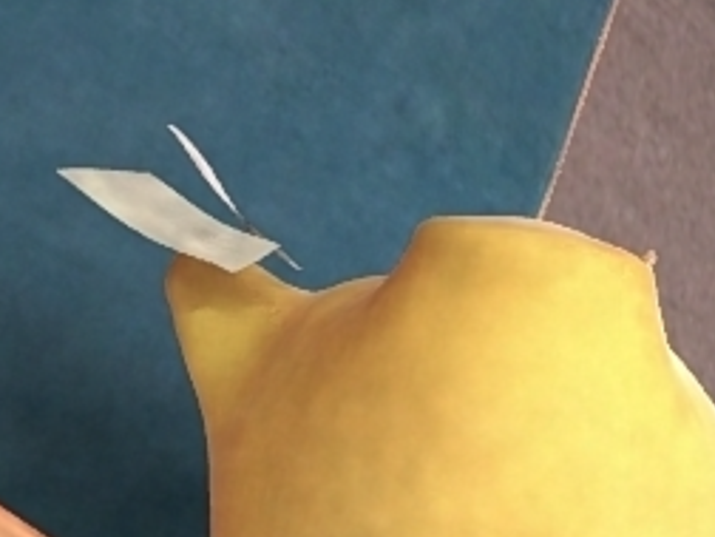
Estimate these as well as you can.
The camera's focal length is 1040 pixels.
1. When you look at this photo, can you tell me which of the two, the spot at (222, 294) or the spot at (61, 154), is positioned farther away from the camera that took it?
The spot at (61, 154).
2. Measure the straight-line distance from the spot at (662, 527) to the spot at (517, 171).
Approx. 15.4 inches.
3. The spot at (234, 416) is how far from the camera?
Approx. 7.8 inches.
